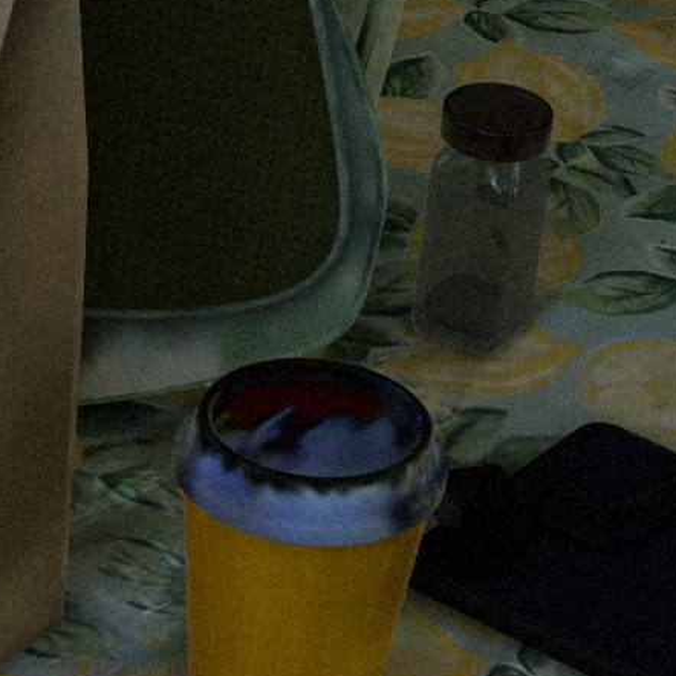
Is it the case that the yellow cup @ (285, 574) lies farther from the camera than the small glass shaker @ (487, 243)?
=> no
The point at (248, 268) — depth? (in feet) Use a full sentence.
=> The photo places the point at (248, 268) at a depth of 6.0 ft.
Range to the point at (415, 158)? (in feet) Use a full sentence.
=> The point at (415, 158) lies at roughly 6.8 ft from the camera.
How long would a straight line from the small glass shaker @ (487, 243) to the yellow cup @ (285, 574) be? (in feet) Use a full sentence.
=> A string stretched from the small glass shaker @ (487, 243) to the yellow cup @ (285, 574) would measure 1.1 ft.
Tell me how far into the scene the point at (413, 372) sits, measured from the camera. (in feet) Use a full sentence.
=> The z-distance from the camera to the point at (413, 372) is 6.3 ft.
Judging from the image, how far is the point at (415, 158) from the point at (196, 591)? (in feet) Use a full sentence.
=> distance from the point at (415, 158) to the point at (196, 591) is roughly 1.6 ft
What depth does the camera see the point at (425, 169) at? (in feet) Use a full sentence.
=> Along the camera's viewing axis, the point at (425, 169) is 6.8 ft out.
